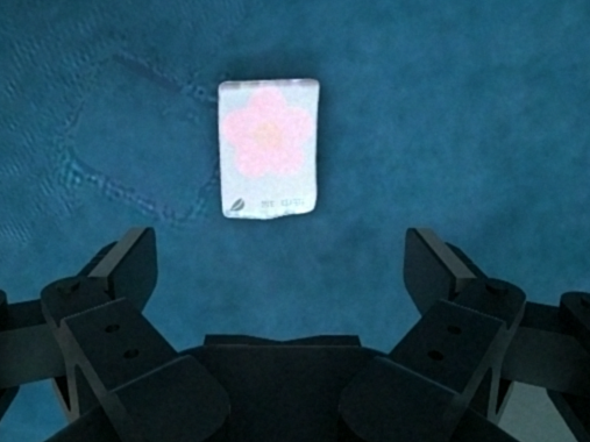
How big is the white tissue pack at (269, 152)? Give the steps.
Real span ≈ 7.9 cm
Edges: (269, 80), (269, 218)
Span in the image = 218 - 80 = 138 px
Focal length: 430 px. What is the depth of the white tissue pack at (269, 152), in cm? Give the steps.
Depth = focal length * real span / span in the image = 430 * 7.9 / 138 = 24.6 cm
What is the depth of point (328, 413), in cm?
6.6
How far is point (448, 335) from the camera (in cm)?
7.5
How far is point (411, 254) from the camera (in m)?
0.139
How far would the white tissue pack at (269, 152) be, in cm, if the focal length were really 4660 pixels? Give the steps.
Depth = focal length * real span / span in the image = 4660 * 7.9 / 138 = 266.8 cm
